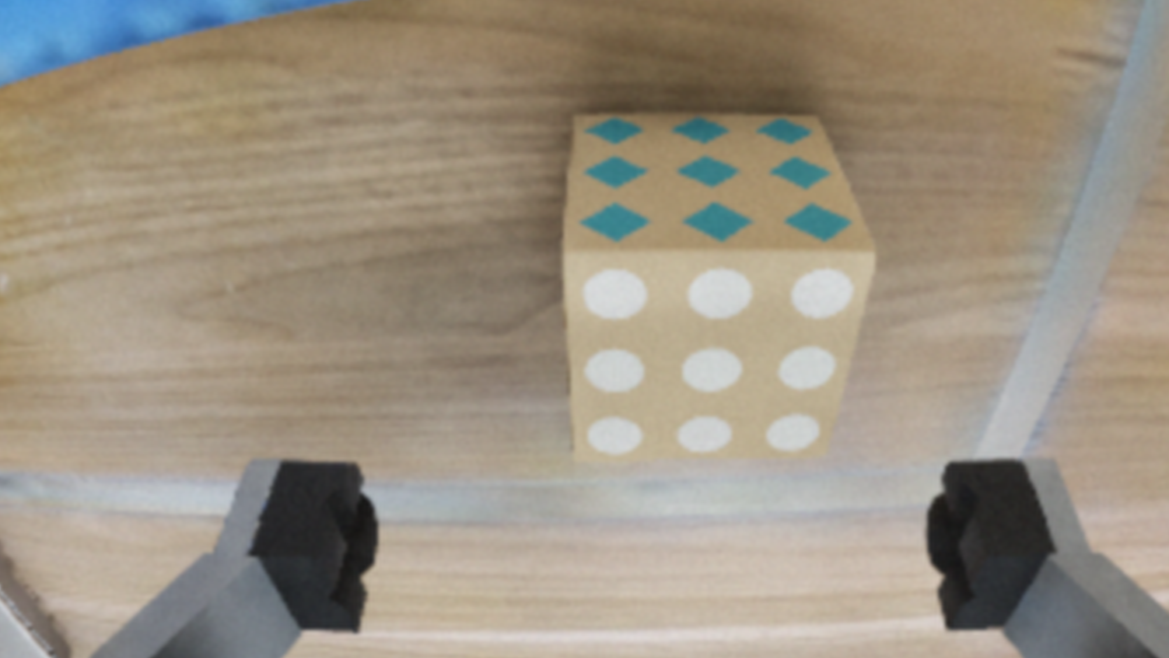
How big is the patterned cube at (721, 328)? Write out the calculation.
Actual size ~ 7.5 cm
Endpoints: (721, 116), (721, 458)
Size in pixels = 458 - 116 = 342 px
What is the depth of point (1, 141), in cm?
18.1
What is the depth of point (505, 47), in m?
0.176
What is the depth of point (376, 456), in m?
0.270
